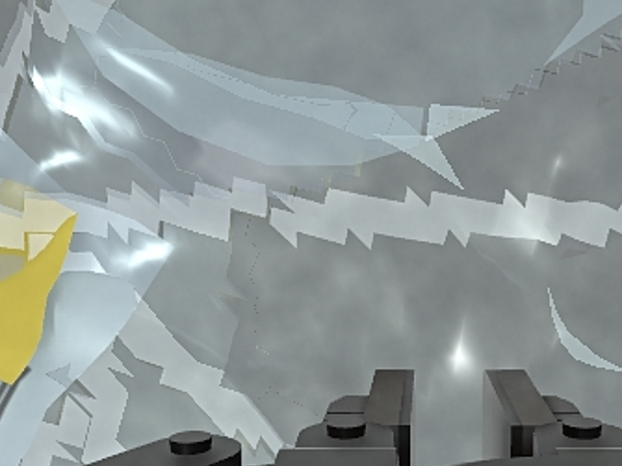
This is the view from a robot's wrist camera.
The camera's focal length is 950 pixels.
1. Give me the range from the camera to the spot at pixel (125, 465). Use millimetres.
Close to 111mm.
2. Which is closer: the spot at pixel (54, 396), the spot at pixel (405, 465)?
The spot at pixel (405, 465), by the look of it.
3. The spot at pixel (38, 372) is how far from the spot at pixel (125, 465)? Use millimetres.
About 92mm, straight-line.
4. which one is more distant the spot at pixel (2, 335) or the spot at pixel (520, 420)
It would be the spot at pixel (2, 335).
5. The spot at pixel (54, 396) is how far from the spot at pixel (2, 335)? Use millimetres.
About 16mm.
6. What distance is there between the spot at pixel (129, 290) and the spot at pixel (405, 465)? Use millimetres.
Just about 84mm.
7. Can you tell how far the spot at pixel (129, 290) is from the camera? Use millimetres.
About 192mm.
